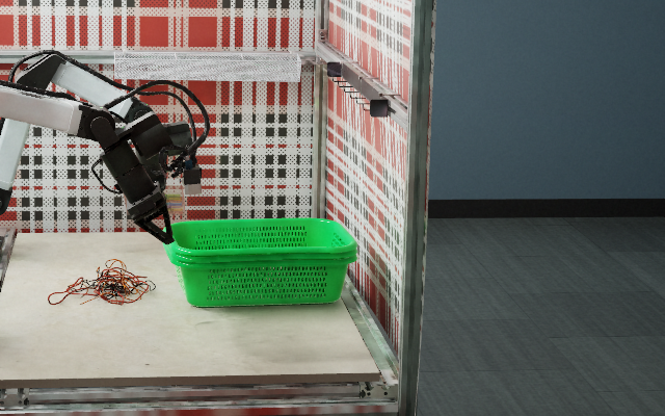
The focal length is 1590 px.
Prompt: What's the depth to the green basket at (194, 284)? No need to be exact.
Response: approx. 10 ft

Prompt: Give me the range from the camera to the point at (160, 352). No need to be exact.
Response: approx. 9 ft

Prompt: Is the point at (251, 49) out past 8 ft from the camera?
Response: yes

